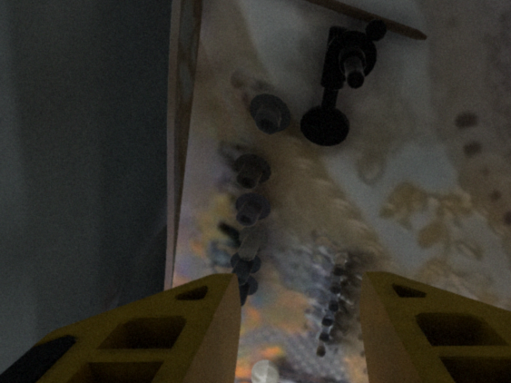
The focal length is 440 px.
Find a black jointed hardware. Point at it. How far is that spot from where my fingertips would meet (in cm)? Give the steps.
Where the fingertips would meet: at (300, 291), depth ~ 9.8 cm
Black jointed hardware: at (356, 47), depth ~ 15.1 cm
Ahead = object depth - fingertip depth = 15.1 - 9.8 = 5.3 cm
Right of the fingertips ~ 2.0 cm
Down from the fingertips ~ -7.3 cm
Total distance = sqrt(ahead**2 + right**2 + down**2) = sqrt(5.3**2 + 2.0**2 + (-7.3)**2) = 9.2 cm
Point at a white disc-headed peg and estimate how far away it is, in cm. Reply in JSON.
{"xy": [267, 374], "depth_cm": 23.6}
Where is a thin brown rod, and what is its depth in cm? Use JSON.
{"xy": [347, 9], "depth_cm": 15.7}
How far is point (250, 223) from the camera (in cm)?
18.7
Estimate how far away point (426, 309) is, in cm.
7.5
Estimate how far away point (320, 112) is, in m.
0.172
